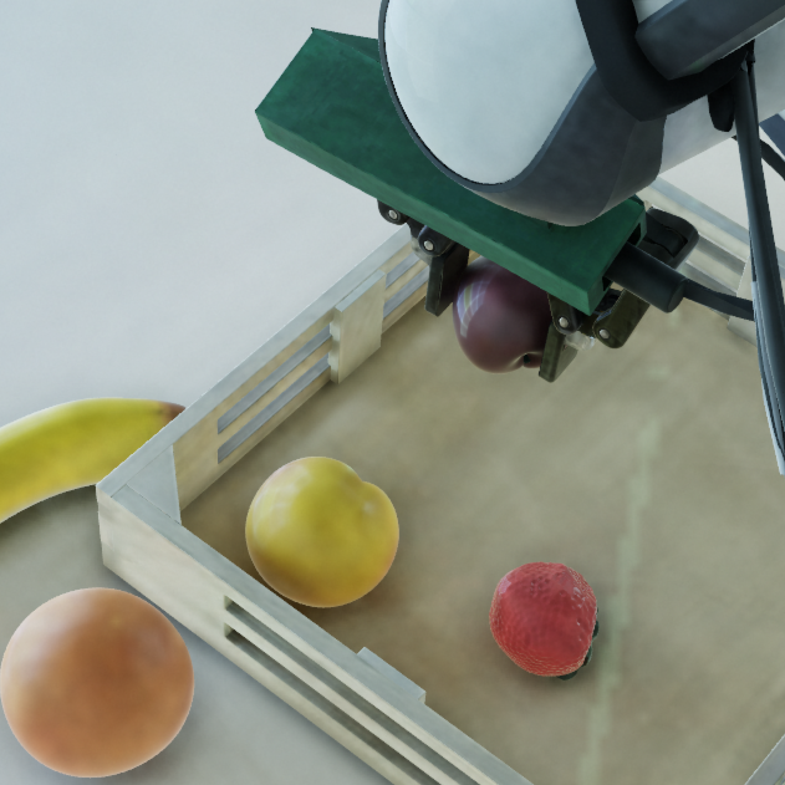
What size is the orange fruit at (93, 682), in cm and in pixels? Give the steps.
True size ~ 7.1 cm
Edge pixels: (9, 725), (182, 638)
Apparent size = sqrt((182 - 9)**2 + (725 - 638)**2) = 194 px
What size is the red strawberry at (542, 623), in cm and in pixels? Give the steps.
True size ~ 4.6 cm
Edge pixels: (529, 672), (560, 563)
Apparent size = sqrt((560 - 529)**2 + (672 - 563)**2) = 113 px
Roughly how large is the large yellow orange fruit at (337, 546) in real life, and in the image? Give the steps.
True size ~ 6.1 cm
Edge pixels: (258, 489), (381, 578)
Apparent size = sqrt((381 - 258)**2 + (578 - 489)**2) = 152 px
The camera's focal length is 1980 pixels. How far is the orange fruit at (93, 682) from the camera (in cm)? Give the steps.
Depth = focal length * true size / apparent size = 1980 * 7.1 / 194 = 72.5 cm
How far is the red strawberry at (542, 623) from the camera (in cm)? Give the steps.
Depth = focal length * true size / apparent size = 1980 * 4.6 / 113 = 80.6 cm
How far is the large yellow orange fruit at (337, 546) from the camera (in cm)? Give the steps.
Depth = focal length * true size / apparent size = 1980 * 6.1 / 152 = 79.5 cm
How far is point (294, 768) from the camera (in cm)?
78.1
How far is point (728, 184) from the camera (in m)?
0.998
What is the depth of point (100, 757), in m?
0.728
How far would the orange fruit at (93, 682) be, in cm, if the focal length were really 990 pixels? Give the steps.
Depth = focal length * true size / apparent size = 990 * 7.1 / 194 = 36.2 cm
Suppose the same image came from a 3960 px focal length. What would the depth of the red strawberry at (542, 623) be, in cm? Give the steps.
Depth = focal length * true size / apparent size = 3960 * 4.6 / 113 = 161.2 cm
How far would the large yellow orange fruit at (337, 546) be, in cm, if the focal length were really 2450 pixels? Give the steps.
Depth = focal length * true size / apparent size = 2450 * 6.1 / 152 = 98.3 cm
